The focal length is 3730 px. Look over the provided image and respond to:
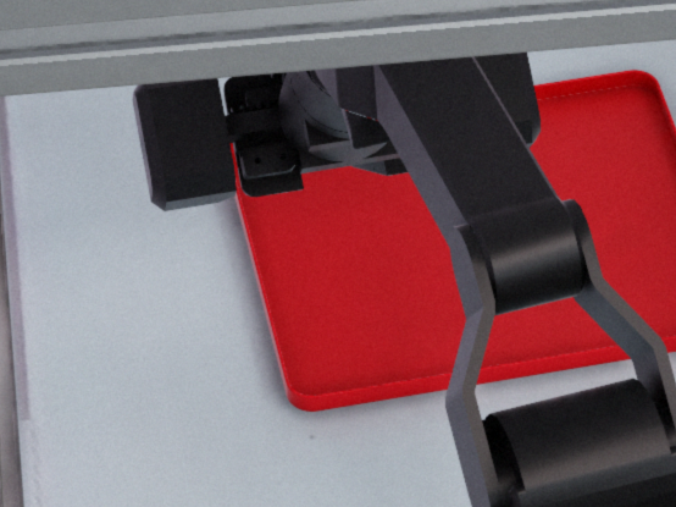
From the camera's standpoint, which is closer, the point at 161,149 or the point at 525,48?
the point at 525,48

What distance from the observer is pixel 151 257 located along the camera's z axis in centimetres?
203.9

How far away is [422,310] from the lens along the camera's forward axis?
2008mm

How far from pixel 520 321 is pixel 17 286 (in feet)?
0.898

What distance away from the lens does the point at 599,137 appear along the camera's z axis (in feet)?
6.872

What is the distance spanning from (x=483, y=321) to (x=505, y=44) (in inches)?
26.46

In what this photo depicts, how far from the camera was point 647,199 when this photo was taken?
2.062 meters

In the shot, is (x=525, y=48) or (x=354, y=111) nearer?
(x=525, y=48)

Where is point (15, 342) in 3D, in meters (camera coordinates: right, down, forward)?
(-0.173, 0.048, 1.998)

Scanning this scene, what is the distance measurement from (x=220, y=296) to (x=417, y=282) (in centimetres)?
10.7

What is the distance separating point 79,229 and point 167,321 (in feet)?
0.281

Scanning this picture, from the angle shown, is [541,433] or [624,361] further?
[624,361]

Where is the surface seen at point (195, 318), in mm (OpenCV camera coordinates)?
(-77, 35, 2008)

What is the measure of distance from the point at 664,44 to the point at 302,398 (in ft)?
1.127

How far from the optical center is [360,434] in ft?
6.402

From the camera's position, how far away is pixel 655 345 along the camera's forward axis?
1.440 m

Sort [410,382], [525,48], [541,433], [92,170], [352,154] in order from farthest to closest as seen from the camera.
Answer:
[92,170]
[410,382]
[352,154]
[541,433]
[525,48]

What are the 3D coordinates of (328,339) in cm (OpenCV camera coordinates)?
(-0.5, 4.6, 199.5)

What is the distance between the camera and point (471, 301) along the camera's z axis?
1.449 metres

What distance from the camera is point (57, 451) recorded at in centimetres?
194.6

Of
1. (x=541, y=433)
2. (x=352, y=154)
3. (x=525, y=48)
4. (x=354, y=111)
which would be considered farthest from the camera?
(x=352, y=154)

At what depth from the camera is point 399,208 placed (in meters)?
2.060

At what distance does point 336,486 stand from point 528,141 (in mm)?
259
